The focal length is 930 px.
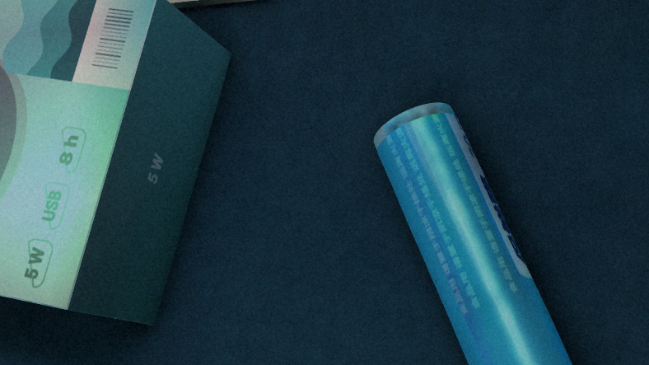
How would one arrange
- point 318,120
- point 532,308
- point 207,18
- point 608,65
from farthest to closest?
1. point 207,18
2. point 318,120
3. point 608,65
4. point 532,308

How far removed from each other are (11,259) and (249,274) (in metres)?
0.122

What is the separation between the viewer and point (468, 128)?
497 millimetres

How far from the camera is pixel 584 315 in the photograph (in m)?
0.454

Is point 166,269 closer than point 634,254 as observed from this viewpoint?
No

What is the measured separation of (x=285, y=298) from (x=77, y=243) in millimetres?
113

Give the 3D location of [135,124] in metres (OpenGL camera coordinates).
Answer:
(-0.094, 0.029, -0.472)

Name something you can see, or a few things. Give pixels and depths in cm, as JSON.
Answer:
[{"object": "teal product box", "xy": [48, 119], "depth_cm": 47.3}, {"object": "blue cylindrical tube", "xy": [459, 231], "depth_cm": 43.6}]

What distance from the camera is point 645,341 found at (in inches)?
17.45

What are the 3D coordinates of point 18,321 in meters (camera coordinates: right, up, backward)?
(-0.173, -0.079, -0.536)

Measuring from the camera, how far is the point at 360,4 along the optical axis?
21.08 inches

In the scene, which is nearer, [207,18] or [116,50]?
[116,50]

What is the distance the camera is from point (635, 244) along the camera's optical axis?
0.457m

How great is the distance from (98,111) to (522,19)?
9.06 inches

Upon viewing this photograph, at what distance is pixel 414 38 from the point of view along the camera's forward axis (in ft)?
1.708

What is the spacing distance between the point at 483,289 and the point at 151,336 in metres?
0.192

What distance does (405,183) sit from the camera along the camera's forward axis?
1.494 feet

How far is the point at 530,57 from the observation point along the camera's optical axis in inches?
19.66
